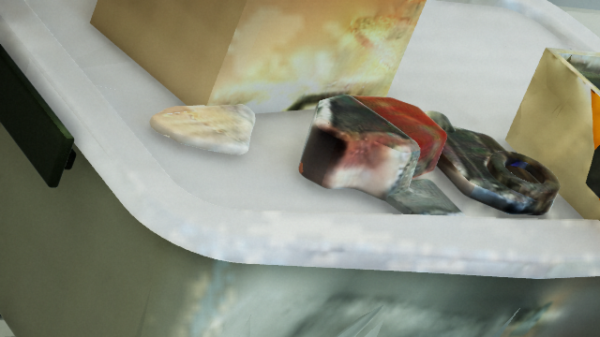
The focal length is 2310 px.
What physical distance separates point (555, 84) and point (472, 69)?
11.7 centimetres

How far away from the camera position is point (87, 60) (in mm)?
1191

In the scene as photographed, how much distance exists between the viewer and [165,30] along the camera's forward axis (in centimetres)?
119.0

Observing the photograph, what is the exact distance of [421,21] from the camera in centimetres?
141.7

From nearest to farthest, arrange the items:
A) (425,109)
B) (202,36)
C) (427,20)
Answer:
(202,36), (425,109), (427,20)

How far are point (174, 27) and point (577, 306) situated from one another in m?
0.263

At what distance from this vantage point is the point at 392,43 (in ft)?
4.113

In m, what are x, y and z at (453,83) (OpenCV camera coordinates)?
(0.089, -0.049, 1.347)

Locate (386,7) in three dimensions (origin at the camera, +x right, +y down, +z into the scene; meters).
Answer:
(0.046, -0.086, 1.233)

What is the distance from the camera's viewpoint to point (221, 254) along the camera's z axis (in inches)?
42.17

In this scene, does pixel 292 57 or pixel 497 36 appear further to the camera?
pixel 497 36

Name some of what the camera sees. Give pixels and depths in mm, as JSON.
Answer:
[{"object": "small grey slab", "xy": [428, 194], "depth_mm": 1188}]

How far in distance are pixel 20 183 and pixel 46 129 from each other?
0.315ft

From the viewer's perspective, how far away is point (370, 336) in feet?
3.827

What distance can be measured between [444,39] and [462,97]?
8.1 centimetres

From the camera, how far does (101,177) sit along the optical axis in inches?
43.26

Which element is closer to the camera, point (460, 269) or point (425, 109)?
point (460, 269)

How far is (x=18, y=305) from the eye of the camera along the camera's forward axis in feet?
4.030
